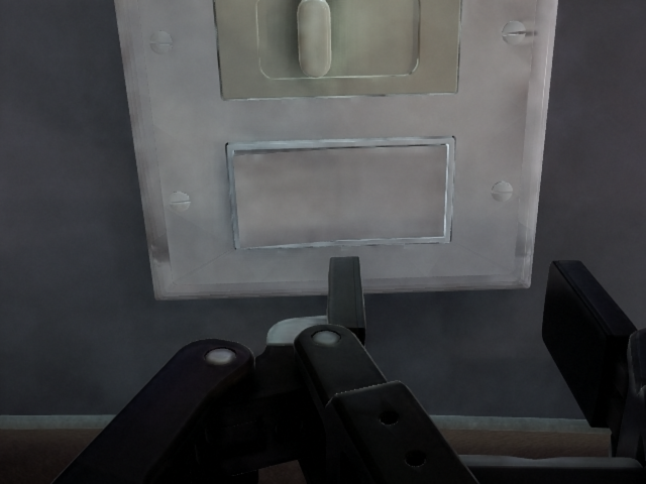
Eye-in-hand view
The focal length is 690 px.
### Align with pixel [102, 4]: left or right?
Left

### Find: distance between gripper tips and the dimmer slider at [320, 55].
About 7.1 centimeters

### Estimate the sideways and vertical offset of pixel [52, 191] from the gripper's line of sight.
Left 11.4 centimeters and up 1.2 centimeters

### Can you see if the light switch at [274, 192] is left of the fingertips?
Yes

